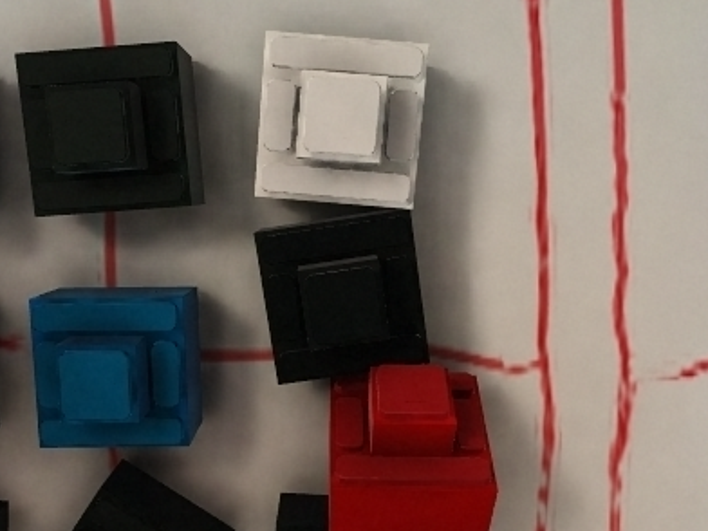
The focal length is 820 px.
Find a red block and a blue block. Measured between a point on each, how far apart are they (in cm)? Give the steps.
Red block: pixel (443, 486), depth ≈ 15.7 cm
Blue block: pixel (143, 374), depth ≈ 16.7 cm
Difference in the image plane ≈ 6.3 cm
Depth difference = 16.7 - 15.7 = 1.0 cm
Distance = √(difference in the image plane² + depth difference²) = √(6.3² + 1.0²) = 6.4 cm
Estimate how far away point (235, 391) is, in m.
0.192
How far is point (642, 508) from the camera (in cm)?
19.5
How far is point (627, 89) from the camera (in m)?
0.179
